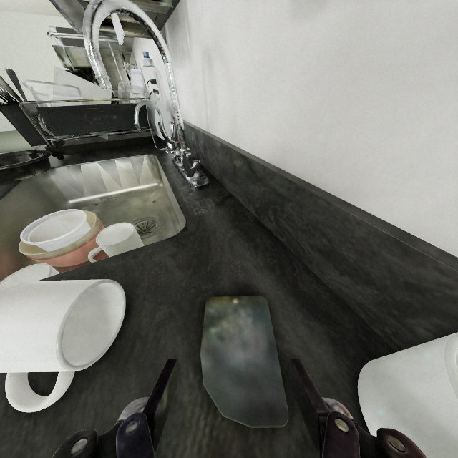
Relative to the end effector, the white mug at 87,324 falls on the left.
For the fingertips to be even with the white mug at 87,324, the arm must advance 4.0 centimetres.
Centering the claw on the spot at pixel 251,170 means moving it 3.7 centimetres right and 21.5 centimetres up.
Among the spot at pixel 268,262 and the spot at pixel 171,348, the end effector's fingertips are closer to the spot at pixel 171,348.
